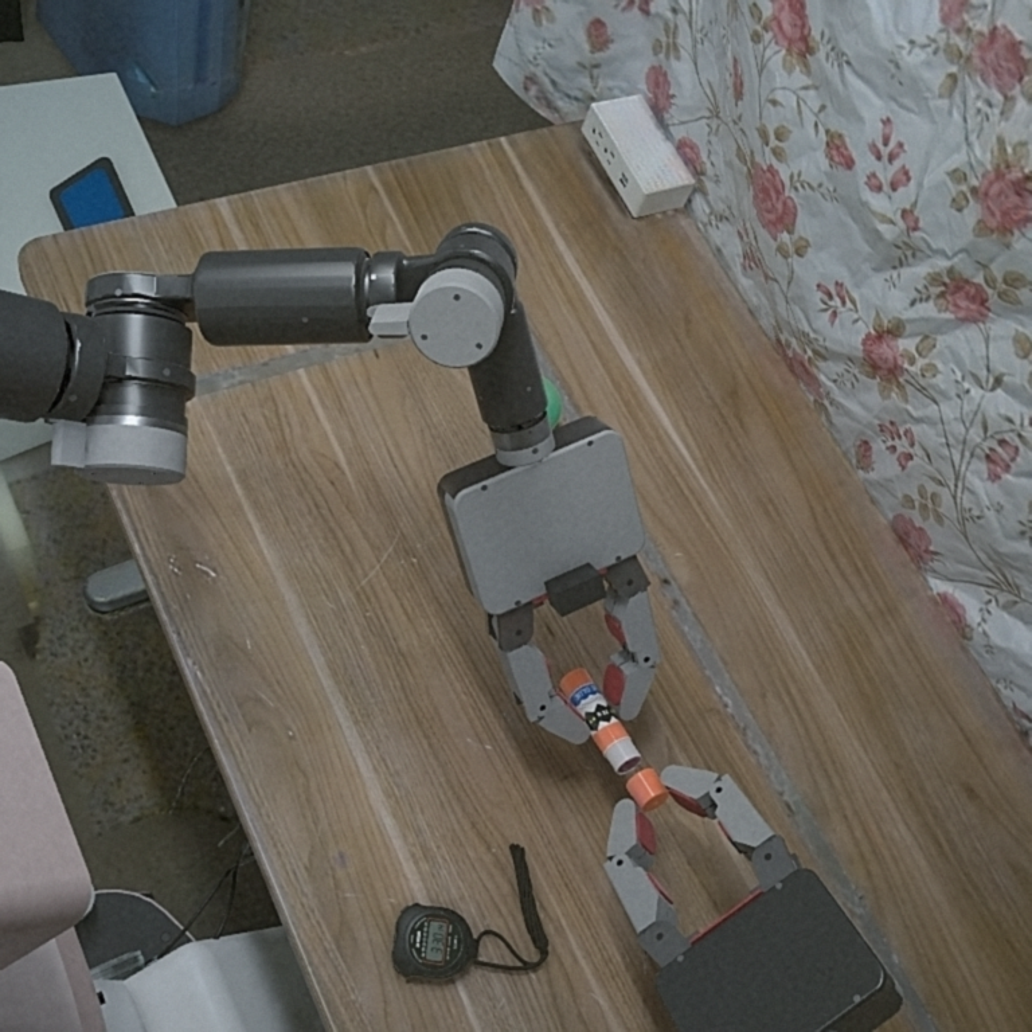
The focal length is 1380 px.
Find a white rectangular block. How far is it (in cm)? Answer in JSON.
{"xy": [632, 171], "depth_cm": 156.1}
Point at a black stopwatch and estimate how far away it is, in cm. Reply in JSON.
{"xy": [433, 941], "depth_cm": 114.3}
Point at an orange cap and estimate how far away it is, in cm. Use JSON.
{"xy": [645, 797], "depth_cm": 111.8}
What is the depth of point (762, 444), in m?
1.482
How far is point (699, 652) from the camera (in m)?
1.347
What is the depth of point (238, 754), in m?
1.199
